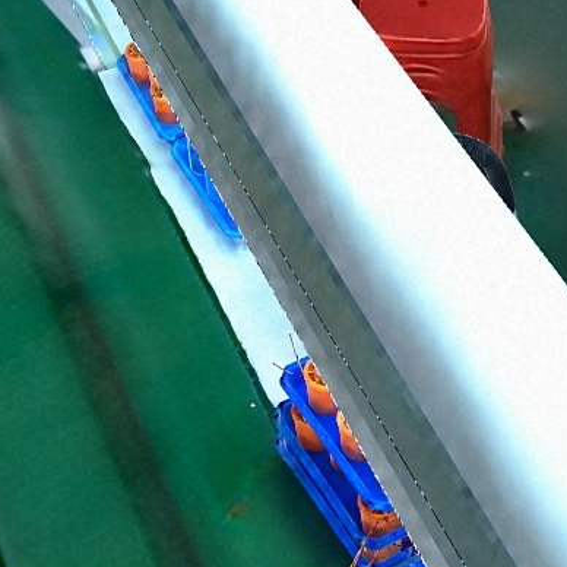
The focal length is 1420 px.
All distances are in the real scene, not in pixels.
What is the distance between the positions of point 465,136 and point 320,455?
490mm

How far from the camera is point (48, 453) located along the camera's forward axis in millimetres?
1881

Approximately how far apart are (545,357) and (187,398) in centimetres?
107.5

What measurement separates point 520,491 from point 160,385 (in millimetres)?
982

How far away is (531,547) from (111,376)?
101.4 centimetres

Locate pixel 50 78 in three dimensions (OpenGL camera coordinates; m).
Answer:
(-0.396, 0.349, -2.440)

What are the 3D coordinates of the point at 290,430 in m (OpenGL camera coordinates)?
(0.008, -0.181, -1.750)

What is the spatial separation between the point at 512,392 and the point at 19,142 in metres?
1.498

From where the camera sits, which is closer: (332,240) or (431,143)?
(431,143)

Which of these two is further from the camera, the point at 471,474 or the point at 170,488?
the point at 170,488

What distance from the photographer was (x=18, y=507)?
1823 mm

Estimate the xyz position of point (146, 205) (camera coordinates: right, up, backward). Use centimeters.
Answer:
(-21.1, 12.1, -220.4)

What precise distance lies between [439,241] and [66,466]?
962 mm

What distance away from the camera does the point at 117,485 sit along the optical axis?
6.028ft

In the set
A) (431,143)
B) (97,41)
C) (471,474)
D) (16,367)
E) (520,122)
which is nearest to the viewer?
(431,143)

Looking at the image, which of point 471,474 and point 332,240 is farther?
point 332,240

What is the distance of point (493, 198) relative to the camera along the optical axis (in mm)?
906

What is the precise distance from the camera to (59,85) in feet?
7.955

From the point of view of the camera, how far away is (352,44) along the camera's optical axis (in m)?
1.077

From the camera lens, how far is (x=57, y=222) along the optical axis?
2.189 m

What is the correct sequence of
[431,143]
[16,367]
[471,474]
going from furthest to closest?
[16,367] > [471,474] > [431,143]

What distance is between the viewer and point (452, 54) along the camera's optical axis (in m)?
2.864

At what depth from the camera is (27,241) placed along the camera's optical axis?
216.4 centimetres
